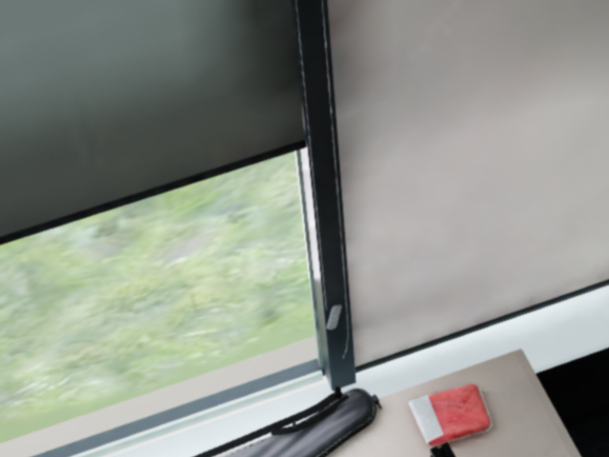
Please work out how wide the red packet at (460, 403) is. Answer in a sentence.
That'd be about 0.21 metres.
